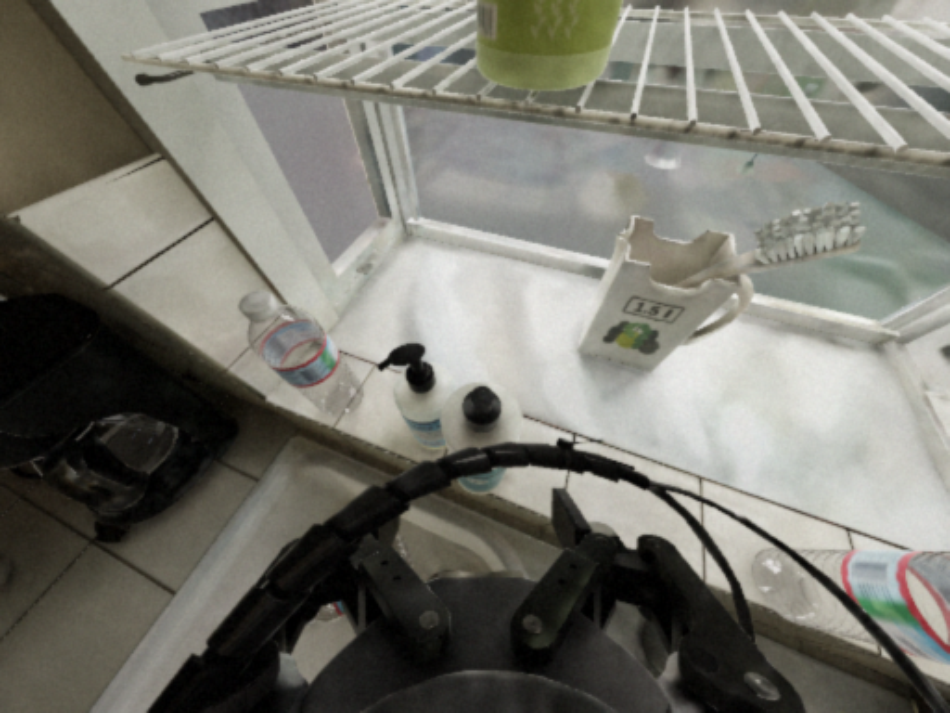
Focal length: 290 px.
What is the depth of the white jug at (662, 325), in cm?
38.1
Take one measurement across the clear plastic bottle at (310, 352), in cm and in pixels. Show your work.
Actual span ≈ 6.7 cm
Opposite edges: (285, 382), (326, 334)
Span in pixels = √((326 − 285)² + (382 − 334)²) = 63 px
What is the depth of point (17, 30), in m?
0.176
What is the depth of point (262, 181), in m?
0.323
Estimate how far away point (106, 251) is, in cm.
23.2
